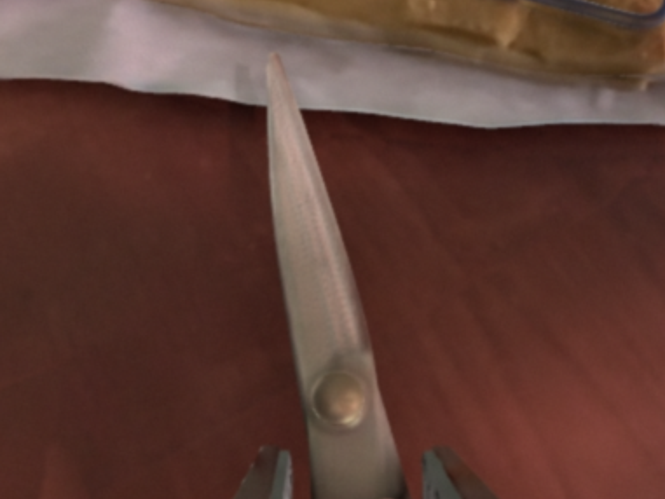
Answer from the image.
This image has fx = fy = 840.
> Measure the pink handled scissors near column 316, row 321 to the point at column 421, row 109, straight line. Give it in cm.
11.4
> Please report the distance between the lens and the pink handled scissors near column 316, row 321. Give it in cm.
20.2
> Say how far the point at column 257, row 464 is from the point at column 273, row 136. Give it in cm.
9.1
